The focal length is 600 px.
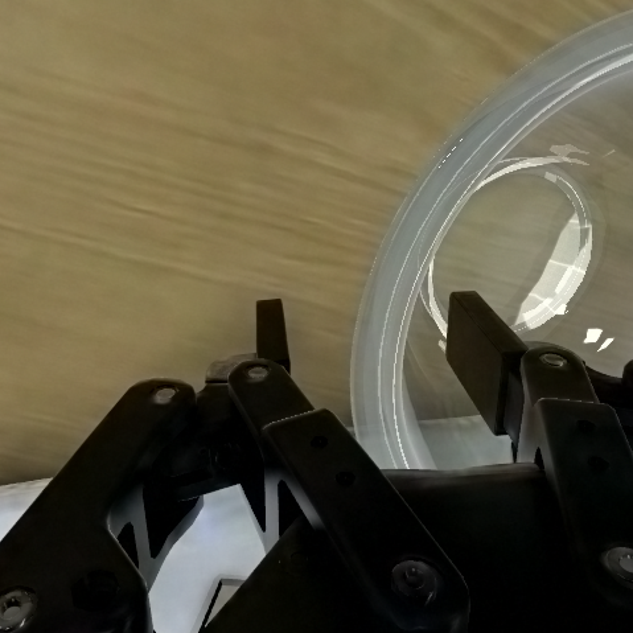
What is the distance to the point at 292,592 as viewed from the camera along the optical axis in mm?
81

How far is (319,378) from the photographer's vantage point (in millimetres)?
242

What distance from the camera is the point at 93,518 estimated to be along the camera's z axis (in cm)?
8.7

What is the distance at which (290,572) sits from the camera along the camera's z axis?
0.084 m

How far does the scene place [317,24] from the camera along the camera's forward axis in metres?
0.184

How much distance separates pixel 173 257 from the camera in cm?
20.3

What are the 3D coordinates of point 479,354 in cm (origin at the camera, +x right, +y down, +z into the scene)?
(3.9, 0.8, 15.2)

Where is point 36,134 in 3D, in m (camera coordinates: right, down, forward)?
(-0.087, -0.057, 0.174)

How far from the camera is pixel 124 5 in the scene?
0.166 m

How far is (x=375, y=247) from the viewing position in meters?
0.224

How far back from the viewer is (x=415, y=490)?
0.098m

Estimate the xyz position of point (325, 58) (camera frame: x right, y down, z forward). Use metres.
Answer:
(0.002, -0.086, 0.189)

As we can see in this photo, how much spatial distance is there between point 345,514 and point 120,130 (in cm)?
14.5

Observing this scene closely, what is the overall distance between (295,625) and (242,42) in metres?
0.162
